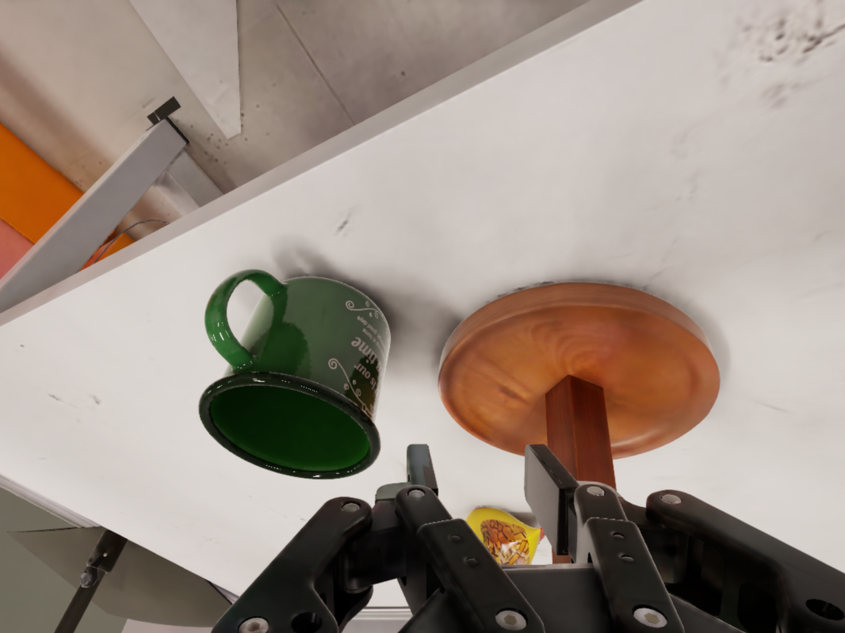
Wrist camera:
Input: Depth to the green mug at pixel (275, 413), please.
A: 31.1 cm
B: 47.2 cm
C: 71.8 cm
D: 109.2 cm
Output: A
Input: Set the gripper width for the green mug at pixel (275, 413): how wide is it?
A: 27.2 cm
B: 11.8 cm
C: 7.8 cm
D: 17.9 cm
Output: C
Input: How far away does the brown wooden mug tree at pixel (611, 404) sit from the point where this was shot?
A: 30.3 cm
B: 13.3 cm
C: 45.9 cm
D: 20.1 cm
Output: A
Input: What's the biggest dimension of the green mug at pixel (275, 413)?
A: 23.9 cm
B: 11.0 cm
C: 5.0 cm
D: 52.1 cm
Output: B
